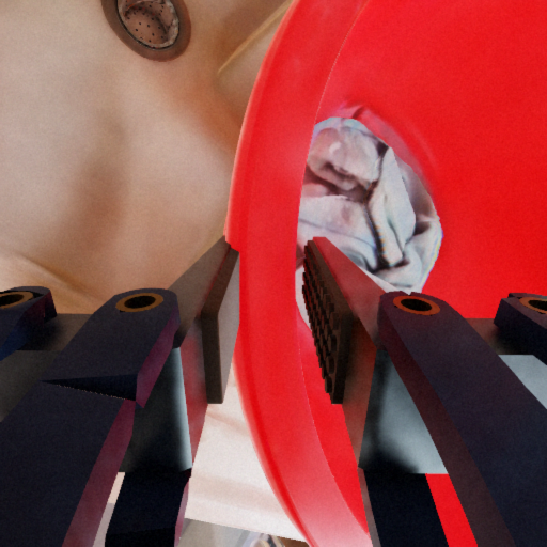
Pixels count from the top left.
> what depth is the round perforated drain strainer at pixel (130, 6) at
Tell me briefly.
42.1 centimeters, roughly.
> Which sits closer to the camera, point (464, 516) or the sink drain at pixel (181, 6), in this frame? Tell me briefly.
Point (464, 516) is closer to the camera.
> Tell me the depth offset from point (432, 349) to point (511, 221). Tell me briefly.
It's 26.3 centimeters farther away.
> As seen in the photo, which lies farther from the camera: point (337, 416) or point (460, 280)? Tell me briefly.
Point (460, 280) is more distant.
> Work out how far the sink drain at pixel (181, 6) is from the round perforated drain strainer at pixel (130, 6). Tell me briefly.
7.4 centimeters or so.
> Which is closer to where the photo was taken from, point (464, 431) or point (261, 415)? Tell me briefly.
Going with point (464, 431).
